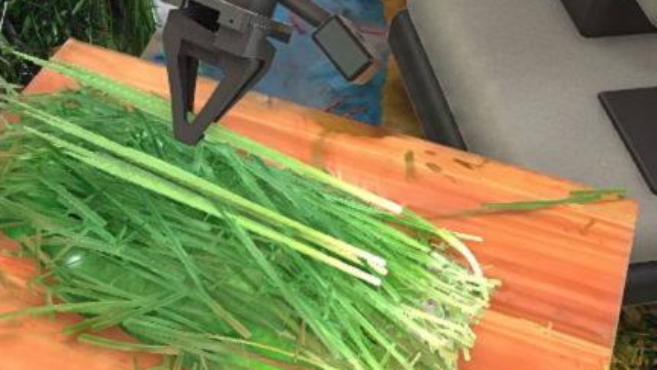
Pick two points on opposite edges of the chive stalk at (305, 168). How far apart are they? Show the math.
Actual span ≈ 14.7 cm
Opposite edges: (207, 128), (401, 207)
Apparent span = sqrt((401 - 207)^2 + (207 - 128)^2) = 209 px
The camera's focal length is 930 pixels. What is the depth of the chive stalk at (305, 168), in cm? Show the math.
Depth = focal length * actual span / apparent span = 930 * 14.7 / 209 = 65.4 cm
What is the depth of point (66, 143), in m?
0.710
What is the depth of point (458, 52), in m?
1.081
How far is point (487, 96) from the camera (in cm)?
103.0
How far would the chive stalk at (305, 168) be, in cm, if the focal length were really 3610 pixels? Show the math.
Depth = focal length * actual span / apparent span = 3610 * 14.7 / 209 = 253.9 cm
